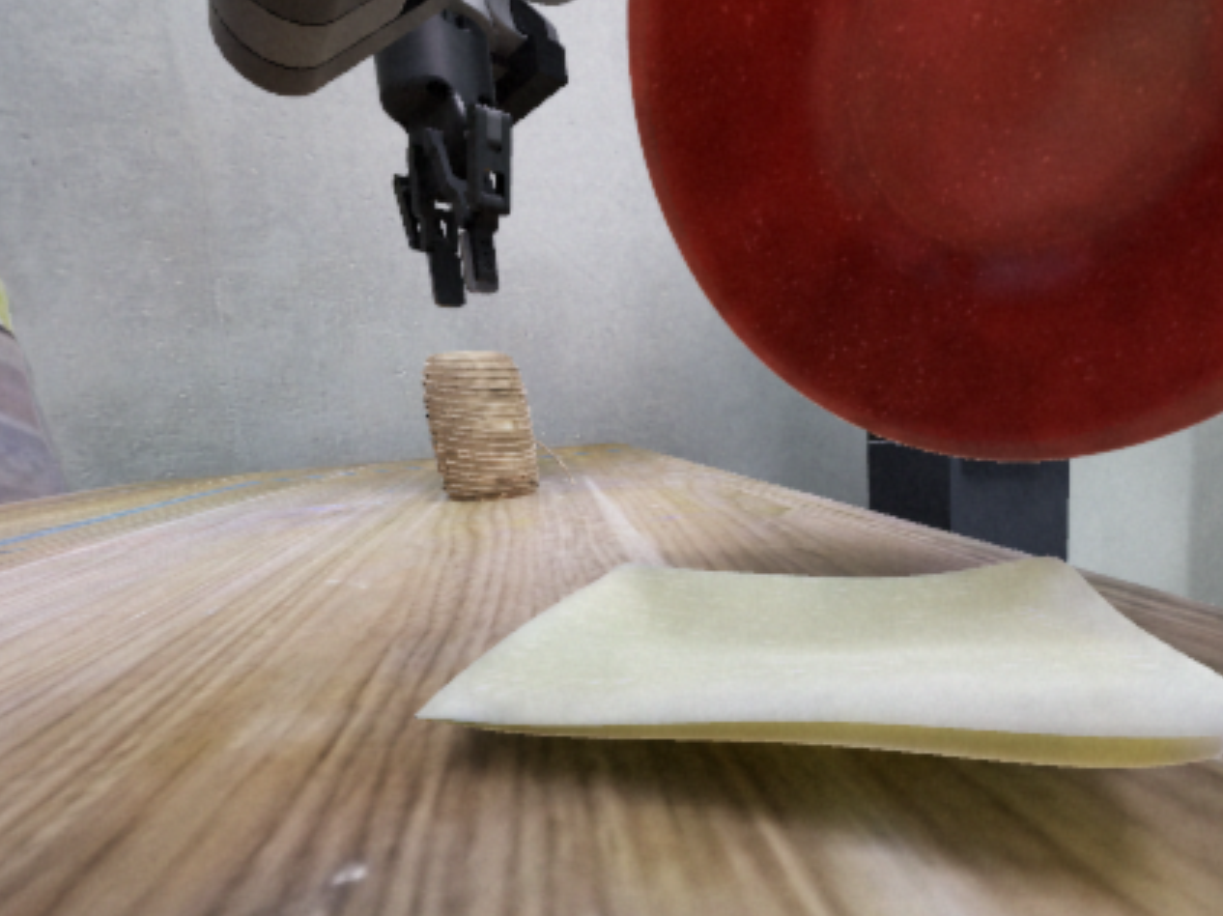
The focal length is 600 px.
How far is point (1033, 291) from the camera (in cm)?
17.3
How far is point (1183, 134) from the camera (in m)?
0.136
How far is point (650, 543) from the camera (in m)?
0.240
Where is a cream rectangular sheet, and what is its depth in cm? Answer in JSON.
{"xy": [1094, 685], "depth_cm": 5.8}
